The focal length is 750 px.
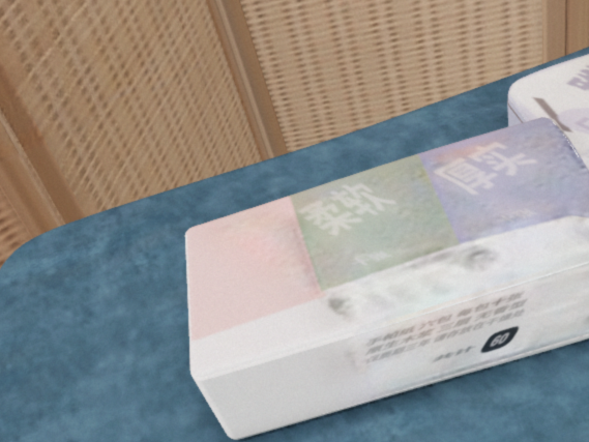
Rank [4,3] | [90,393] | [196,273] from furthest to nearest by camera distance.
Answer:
[4,3] > [90,393] > [196,273]

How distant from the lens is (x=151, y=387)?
0.314 m

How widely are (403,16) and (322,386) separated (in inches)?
38.16

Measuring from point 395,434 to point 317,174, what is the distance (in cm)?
15.7

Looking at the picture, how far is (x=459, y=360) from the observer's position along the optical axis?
274mm

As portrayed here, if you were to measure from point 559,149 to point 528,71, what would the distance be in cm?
12.9

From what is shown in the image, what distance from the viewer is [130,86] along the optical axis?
93.6cm

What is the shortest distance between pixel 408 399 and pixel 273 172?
0.159 meters

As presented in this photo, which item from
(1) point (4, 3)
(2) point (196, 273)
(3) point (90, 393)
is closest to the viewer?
(2) point (196, 273)

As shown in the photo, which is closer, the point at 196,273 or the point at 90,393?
the point at 196,273

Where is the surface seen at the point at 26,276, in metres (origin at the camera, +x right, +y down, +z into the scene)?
(-0.138, 0.029, 0.386)

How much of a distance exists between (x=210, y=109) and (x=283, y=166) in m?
0.759

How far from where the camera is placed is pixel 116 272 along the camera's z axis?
371mm

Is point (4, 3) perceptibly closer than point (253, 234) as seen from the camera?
No

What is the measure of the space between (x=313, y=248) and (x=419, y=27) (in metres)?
0.950

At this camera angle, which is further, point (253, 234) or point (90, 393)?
point (90, 393)

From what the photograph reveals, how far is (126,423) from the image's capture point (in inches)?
11.97

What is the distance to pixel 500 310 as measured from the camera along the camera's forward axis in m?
0.260

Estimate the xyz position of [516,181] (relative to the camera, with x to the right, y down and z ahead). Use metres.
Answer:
(0.083, -0.015, 0.284)

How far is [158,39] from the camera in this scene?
3.266 feet

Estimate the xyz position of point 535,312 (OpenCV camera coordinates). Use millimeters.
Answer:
(85, 32, 264)

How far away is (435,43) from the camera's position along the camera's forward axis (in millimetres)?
1182

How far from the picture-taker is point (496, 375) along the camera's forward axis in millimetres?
279
